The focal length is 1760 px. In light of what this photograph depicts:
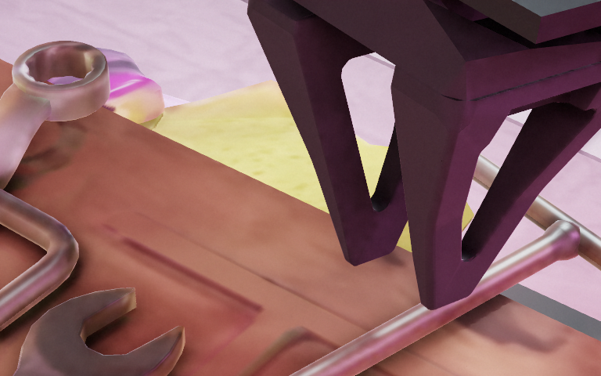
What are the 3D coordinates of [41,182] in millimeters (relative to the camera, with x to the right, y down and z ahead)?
(-75, -2, 507)

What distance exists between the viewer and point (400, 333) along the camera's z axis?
17.47 inches

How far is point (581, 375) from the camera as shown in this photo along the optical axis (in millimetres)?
441

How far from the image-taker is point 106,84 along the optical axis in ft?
1.68

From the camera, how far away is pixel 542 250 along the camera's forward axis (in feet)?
1.54

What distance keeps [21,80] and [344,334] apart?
12.5cm

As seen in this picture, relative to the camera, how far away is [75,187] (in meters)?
0.51

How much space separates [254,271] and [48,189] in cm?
7.0

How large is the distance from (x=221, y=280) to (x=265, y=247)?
18 mm

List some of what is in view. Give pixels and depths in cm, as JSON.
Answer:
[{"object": "large ring spanner", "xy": [19, 124], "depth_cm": 50.1}]

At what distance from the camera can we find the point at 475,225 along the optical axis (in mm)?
422

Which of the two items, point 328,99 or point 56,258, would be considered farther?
point 56,258

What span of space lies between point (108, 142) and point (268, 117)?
19.26 inches

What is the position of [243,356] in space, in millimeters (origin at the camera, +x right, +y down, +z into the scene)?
(-14, 43, 448)

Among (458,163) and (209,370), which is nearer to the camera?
(458,163)

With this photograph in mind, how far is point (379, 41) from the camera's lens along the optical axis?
37.4 centimetres

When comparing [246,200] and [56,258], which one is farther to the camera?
[246,200]

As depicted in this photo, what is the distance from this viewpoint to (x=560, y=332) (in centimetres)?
45.4
